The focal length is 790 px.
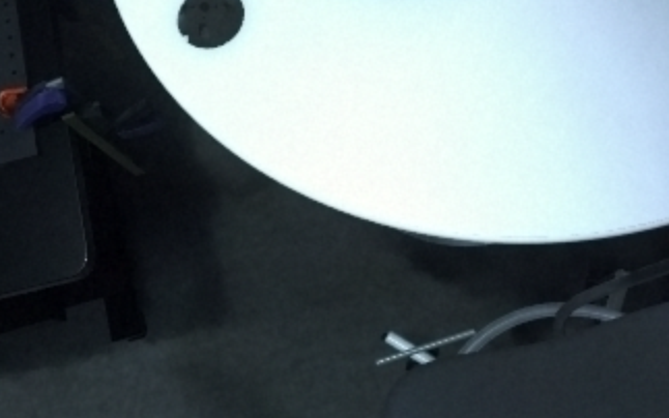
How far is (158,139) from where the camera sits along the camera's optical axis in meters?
1.936

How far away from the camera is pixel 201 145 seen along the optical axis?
192.0cm

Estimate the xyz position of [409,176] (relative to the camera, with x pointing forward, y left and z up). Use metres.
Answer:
(0.757, -0.068, 0.033)

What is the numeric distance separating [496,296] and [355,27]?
1104 millimetres

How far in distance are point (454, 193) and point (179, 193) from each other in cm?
125.5

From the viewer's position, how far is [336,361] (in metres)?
1.792

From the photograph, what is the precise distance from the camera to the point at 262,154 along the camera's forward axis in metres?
0.777

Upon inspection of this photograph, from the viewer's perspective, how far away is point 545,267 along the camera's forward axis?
70.17 inches

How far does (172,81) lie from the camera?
80.2 centimetres

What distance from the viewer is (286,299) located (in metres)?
1.828

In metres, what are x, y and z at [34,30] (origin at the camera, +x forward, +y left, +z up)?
(0.993, 0.400, 0.237)

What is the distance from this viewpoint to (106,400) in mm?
1828

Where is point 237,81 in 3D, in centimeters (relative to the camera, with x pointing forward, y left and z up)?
(79.4, 10.2, 13.2)

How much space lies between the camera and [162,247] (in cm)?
188.2

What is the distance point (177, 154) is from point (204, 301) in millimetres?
365
